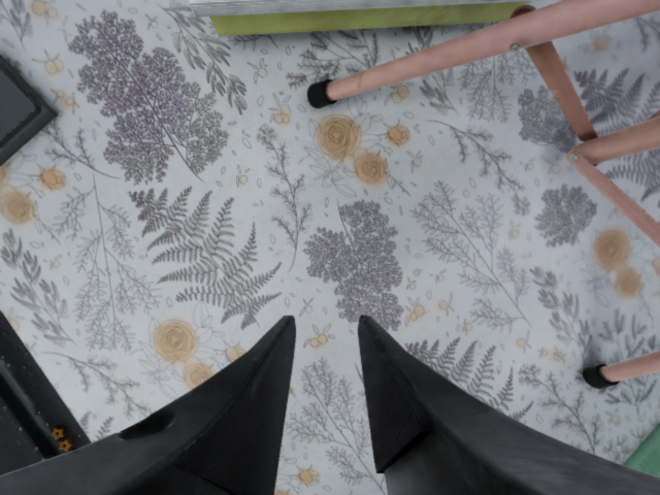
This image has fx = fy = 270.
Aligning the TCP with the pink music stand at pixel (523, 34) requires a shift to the right.
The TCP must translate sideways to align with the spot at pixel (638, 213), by twenty-one centimetres to the right.
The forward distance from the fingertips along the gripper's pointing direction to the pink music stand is nine centimetres.
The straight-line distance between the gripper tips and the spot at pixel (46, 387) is thirty-two centimetres.
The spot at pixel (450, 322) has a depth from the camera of twenty-six centimetres.
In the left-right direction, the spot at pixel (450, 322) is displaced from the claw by twelve centimetres to the right.
